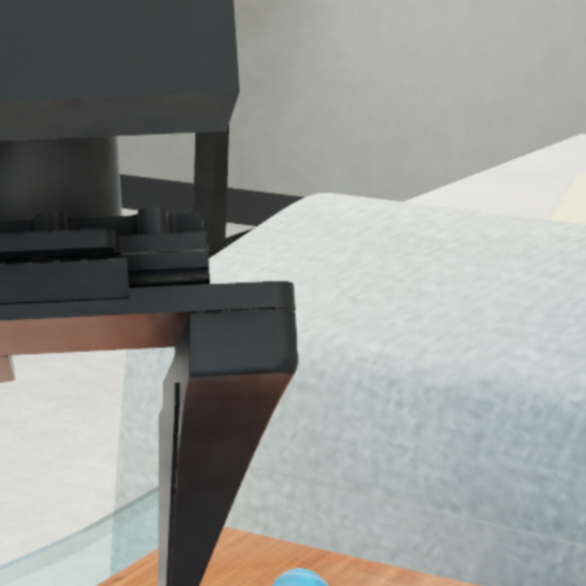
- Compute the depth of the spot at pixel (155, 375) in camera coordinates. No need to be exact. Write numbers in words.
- Eighty-six centimetres.
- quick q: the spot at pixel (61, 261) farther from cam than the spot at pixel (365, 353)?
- No.
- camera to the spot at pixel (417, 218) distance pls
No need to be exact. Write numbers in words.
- Eighty-seven centimetres.
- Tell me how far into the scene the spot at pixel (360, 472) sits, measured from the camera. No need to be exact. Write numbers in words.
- Eighty-two centimetres.
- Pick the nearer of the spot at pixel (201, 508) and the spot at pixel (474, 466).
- The spot at pixel (201, 508).
